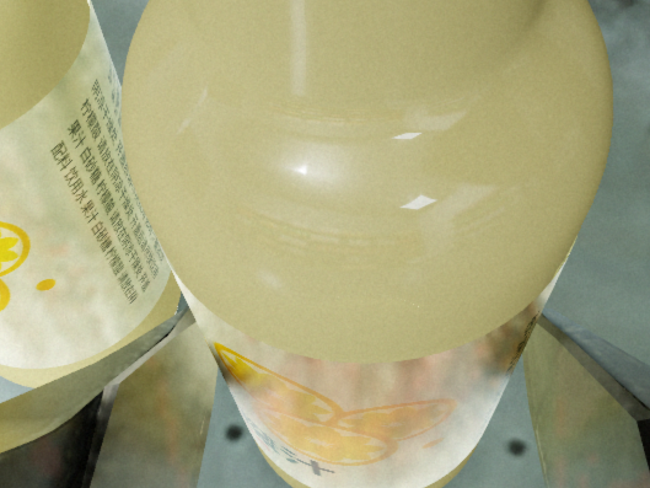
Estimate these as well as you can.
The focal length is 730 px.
Depth estimate for the pale yellow juice bottle @ (333, 33), please.
Answer: 6.4 cm
What's the distance from my viewpoint to the surface at (372, 434)?
Answer: 12.1 cm
Is the gap between the camera and the surface at (640, 148) smaller than 41 cm? Answer yes or no.
Answer: Yes
Please report the distance between the lens and the surface at (12, 178).
Answer: 13.3 cm
Depth estimate for the surface at (320, 435), please.
Answer: 12.5 cm
Along the viewing direction, how far away is the surface at (98, 387)?
Answer: 9.7 cm
For this image, is the surface at (590, 280) less than 50 cm away from the camera? Answer yes or no.
Answer: Yes
